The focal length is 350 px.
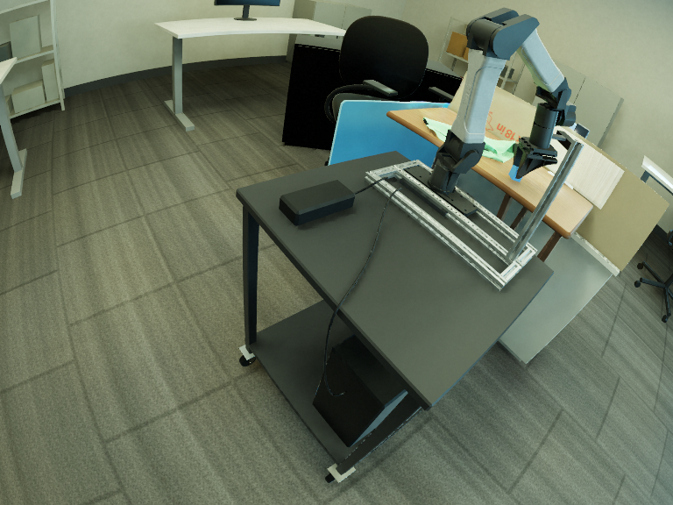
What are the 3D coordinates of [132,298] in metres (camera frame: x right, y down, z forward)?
(-0.813, 0.183, 1.212)

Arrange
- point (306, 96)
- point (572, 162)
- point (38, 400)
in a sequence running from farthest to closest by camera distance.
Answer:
1. point (306, 96)
2. point (38, 400)
3. point (572, 162)

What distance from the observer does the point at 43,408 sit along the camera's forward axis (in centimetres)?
79.8

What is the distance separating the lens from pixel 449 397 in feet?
3.840

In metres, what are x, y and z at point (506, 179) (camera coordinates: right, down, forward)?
(0.447, -0.193, 0.826)

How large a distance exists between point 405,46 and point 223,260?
4.752 feet

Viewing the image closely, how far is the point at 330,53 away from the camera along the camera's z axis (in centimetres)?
184.5

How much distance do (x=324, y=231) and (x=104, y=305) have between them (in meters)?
1.076

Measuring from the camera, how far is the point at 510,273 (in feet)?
1.976

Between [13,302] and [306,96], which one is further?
[306,96]

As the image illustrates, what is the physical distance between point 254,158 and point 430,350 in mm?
1912

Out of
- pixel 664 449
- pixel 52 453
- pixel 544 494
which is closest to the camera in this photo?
pixel 52 453

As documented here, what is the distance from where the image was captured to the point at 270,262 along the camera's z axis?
1.499m

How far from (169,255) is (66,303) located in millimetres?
516

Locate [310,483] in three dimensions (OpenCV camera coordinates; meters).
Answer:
(-0.077, 0.691, 0.878)

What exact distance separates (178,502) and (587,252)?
1.490 metres

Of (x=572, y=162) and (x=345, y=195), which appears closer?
(x=572, y=162)

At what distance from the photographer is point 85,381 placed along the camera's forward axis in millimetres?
922

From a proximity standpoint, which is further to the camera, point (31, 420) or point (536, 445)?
point (536, 445)

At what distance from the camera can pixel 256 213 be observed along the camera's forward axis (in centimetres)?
62.5

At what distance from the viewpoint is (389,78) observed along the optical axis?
1735 millimetres

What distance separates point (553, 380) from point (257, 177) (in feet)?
6.197

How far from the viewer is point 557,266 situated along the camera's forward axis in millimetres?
1050
